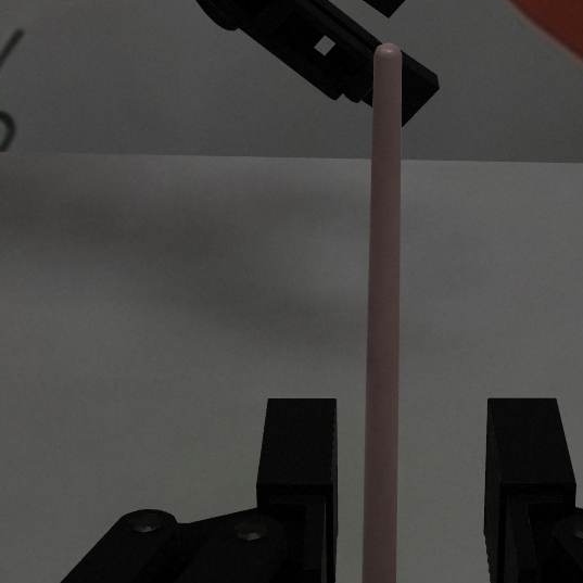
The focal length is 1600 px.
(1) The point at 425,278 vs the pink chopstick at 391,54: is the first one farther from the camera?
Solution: yes
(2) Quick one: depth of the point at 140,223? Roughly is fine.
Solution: 67 cm
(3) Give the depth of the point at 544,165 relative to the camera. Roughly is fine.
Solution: 71 cm
